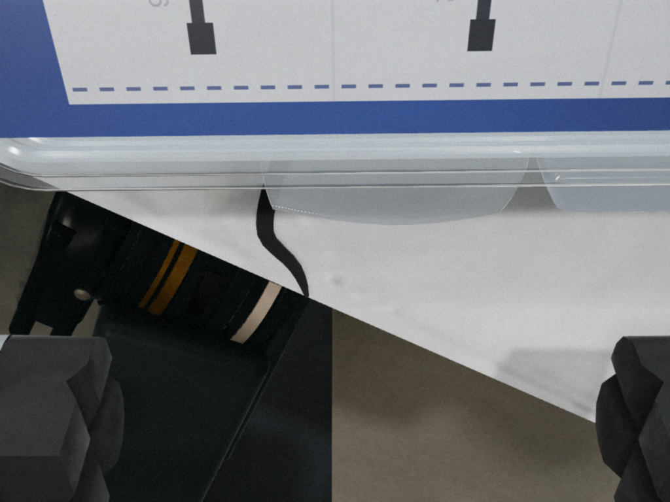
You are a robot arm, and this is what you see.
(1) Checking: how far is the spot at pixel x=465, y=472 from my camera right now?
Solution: 1392 millimetres.
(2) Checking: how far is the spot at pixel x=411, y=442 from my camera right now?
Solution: 1337 millimetres.
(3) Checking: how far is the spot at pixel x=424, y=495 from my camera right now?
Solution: 1439 millimetres.
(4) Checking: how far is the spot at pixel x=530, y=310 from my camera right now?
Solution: 110 millimetres.
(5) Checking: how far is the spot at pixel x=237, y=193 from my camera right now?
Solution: 97 millimetres.
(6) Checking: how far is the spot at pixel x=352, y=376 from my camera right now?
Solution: 1229 millimetres.
